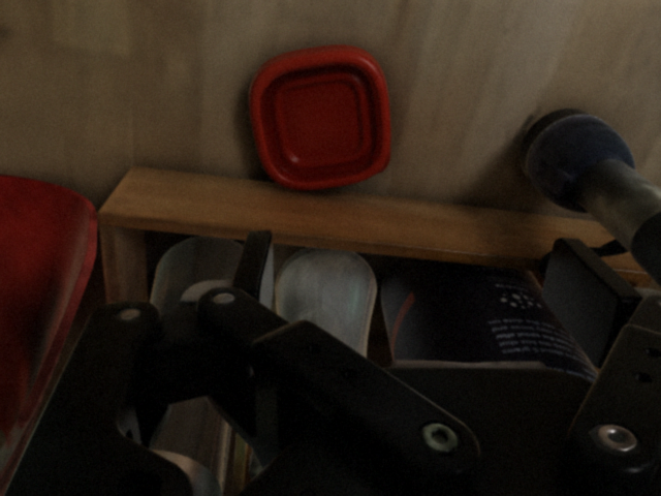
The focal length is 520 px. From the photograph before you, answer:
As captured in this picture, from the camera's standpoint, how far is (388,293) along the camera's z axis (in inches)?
11.23

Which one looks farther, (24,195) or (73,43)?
(24,195)

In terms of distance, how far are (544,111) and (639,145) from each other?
58mm

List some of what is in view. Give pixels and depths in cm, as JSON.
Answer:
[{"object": "small red lid", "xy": [343, 125], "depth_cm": 25.6}, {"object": "pocket torch", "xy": [576, 167], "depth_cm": 22.9}]

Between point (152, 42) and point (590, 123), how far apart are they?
20.4cm

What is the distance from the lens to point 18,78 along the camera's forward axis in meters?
0.243

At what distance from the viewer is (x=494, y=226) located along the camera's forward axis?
0.269 metres

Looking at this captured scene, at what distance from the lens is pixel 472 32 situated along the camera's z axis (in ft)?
0.789

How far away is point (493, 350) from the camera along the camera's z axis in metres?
0.204

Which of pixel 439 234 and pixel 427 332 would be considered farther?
pixel 439 234

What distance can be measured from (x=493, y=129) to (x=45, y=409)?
240 millimetres

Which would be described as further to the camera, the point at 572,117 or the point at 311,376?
the point at 572,117

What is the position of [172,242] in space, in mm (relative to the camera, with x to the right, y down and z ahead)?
(-86, -3, 283)

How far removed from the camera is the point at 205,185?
26.0cm

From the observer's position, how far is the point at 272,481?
0.073 metres

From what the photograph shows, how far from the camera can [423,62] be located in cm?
24.7

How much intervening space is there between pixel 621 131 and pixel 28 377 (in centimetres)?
35.9

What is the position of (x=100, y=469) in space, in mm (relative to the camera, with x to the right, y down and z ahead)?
(-31, 30, 71)
